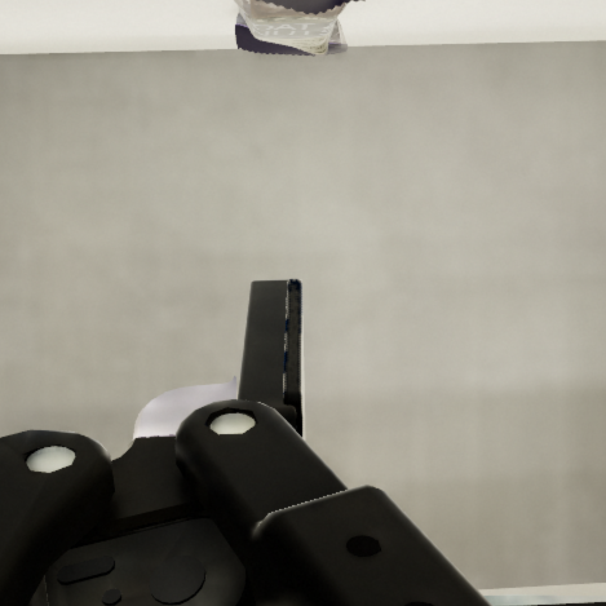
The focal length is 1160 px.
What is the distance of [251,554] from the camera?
104 mm

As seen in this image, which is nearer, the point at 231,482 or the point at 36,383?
the point at 231,482

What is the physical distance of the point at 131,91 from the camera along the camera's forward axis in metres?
0.627

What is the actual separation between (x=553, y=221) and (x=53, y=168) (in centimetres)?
27.9

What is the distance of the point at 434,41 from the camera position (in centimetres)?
62.1

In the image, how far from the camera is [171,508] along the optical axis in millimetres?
117

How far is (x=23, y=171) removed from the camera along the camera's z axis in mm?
629

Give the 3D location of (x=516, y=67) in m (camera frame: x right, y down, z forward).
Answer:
(0.119, -0.131, 0.638)

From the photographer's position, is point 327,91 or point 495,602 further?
point 327,91

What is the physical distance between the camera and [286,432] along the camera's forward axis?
119 mm

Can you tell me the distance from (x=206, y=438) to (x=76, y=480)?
14 millimetres

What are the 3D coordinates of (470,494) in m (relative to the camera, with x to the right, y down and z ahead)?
(0.096, 0.109, 0.666)

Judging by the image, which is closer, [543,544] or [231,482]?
[231,482]

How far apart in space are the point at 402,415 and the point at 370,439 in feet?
0.075

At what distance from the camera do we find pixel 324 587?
3.59 inches

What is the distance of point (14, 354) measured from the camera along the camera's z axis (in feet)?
2.104

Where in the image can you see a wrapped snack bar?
(291, 3)

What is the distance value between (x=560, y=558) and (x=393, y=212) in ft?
0.729
